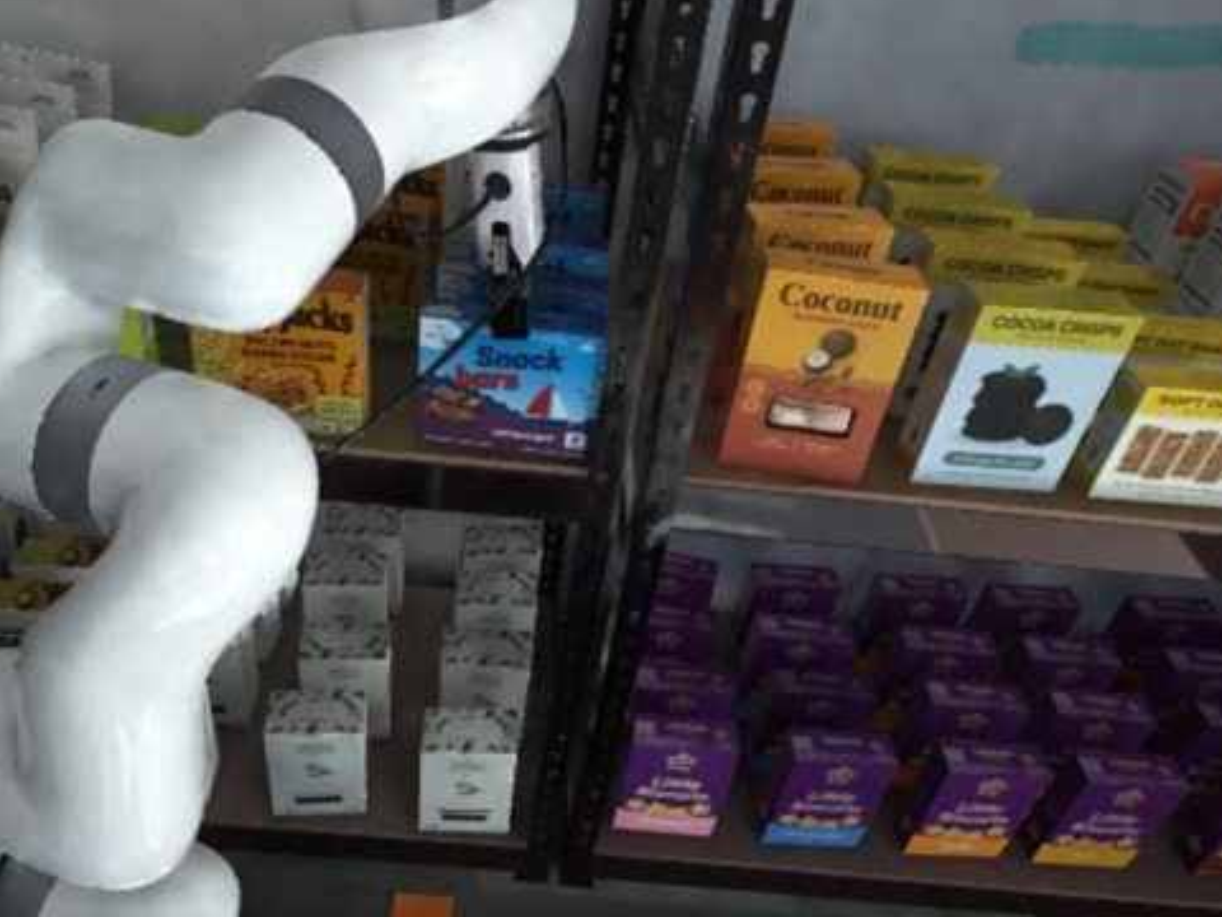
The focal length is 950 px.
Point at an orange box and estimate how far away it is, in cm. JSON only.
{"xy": [798, 385], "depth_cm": 84.5}
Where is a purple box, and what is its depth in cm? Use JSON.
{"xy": [668, 767], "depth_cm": 120.1}
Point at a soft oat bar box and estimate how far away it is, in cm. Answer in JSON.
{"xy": [1169, 441], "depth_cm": 87.1}
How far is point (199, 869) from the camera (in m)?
0.545
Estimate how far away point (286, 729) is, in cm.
116.8
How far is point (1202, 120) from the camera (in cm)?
116.3
